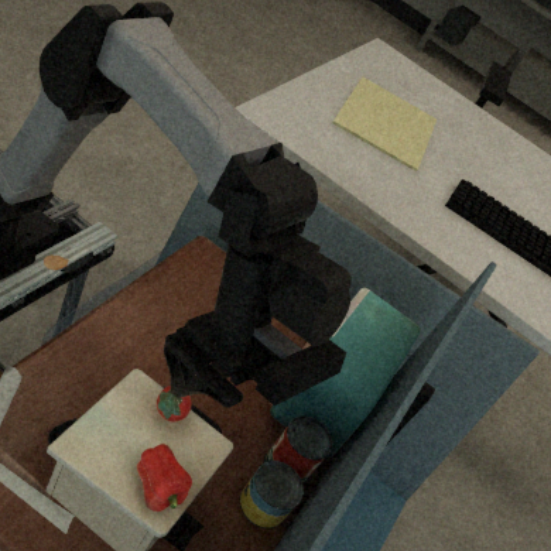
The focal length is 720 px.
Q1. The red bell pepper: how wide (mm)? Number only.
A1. 47

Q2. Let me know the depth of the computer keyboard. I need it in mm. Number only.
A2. 1490

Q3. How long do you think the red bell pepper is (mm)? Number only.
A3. 66

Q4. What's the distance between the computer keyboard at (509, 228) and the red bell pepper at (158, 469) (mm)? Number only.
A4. 1026

